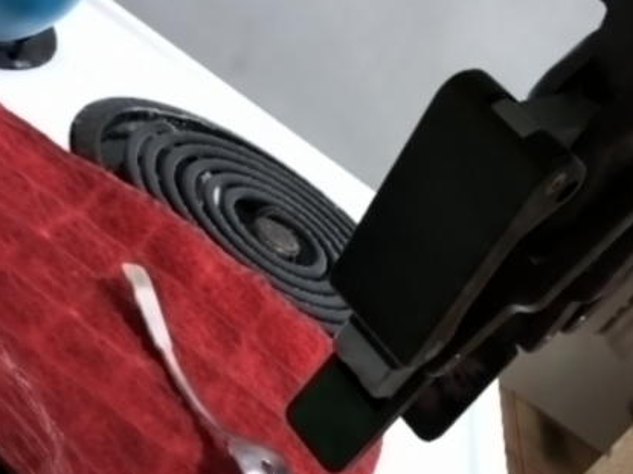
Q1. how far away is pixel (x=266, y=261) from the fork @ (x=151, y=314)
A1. 0.130 m

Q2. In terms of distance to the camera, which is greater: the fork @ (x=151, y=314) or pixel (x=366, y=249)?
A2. the fork @ (x=151, y=314)

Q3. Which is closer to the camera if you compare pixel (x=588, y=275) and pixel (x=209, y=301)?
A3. pixel (x=588, y=275)

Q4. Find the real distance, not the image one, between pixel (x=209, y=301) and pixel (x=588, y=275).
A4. 0.258 m

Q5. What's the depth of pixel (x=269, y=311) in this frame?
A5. 0.511 m

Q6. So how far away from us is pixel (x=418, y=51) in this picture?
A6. 0.958 m

